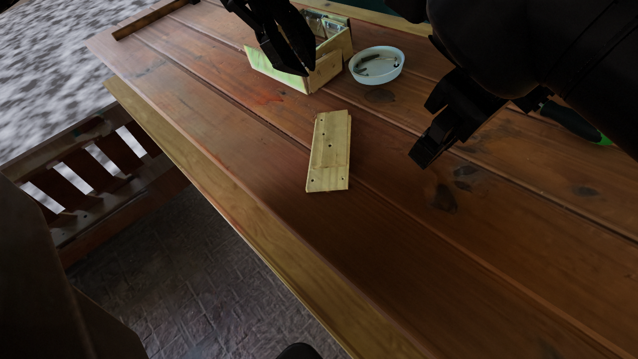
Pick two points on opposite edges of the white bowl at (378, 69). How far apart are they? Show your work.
Real size ~ 10.1 cm
Edge pixels: (351, 73), (404, 56)
Apparent size = sqrt((404 - 351)**2 + (73 - 56)**2) = 56 px
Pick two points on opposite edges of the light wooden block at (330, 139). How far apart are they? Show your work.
Real size ~ 5.3 cm
Edge pixels: (314, 139), (347, 140)
Apparent size = sqrt((347 - 314)**2 + (140 - 139)**2) = 33 px
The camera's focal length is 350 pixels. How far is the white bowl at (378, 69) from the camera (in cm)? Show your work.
Distance from the camera = focal length * real size / apparent size = 350 * 10.1 / 56 = 63.1 cm
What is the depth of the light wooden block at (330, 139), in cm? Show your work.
Distance from the camera = focal length * real size / apparent size = 350 * 5.3 / 33 = 56.2 cm
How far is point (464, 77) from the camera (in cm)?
30.6
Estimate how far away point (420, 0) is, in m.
0.29
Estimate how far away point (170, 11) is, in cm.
108.3
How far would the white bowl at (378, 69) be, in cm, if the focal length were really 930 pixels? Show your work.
Distance from the camera = focal length * real size / apparent size = 930 * 10.1 / 56 = 167.7 cm
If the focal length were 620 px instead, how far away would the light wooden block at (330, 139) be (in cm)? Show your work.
Distance from the camera = focal length * real size / apparent size = 620 * 5.3 / 33 = 99.6 cm
